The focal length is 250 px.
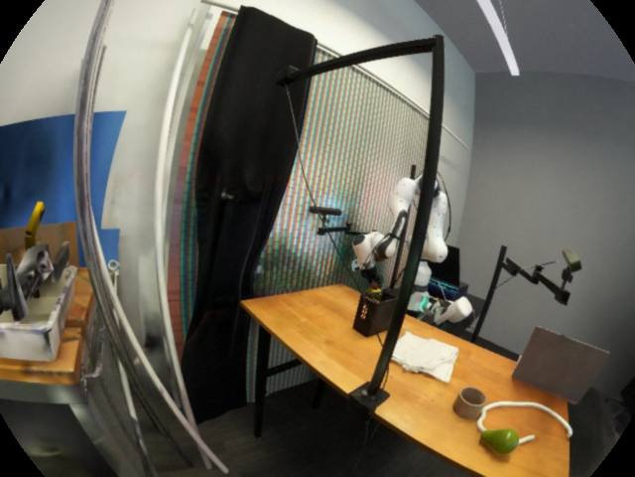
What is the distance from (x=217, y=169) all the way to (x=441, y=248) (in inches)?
41.82

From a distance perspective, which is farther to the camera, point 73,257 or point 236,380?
point 236,380

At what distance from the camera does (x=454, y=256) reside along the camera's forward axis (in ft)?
5.18

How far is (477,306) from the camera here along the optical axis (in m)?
1.51

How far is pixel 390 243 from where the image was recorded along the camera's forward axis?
1.16m

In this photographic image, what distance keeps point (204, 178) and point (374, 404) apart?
0.92 metres

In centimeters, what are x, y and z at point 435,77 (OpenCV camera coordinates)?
(23.9, -32.8, 39.5)

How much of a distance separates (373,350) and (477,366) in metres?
0.39

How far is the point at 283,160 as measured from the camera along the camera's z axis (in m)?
1.05

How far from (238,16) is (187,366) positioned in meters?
1.57

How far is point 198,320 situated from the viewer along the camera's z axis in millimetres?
943

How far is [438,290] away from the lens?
1.61m

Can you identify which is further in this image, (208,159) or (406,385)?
(208,159)

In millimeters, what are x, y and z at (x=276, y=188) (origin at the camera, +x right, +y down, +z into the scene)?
(-179, -218, 1060)

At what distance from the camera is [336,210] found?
1.29m

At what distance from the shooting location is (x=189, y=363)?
37.34 inches

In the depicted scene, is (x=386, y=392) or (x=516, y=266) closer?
(x=386, y=392)
